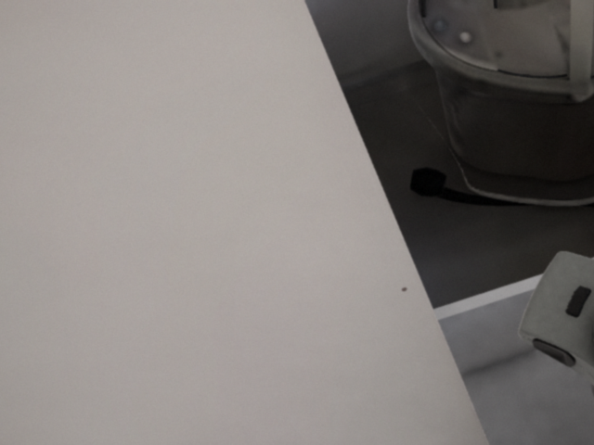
Question: What's the z-distance of the point at [359, 437] from the camera?
Answer: 1.33 metres

Question: How far back from the lens is the point at [258, 229]?
Answer: 1.41 metres

Question: What's the difference between how far the point at [506, 413] is and how far the point at [539, 299] is from the camera?
Answer: 0.35 metres

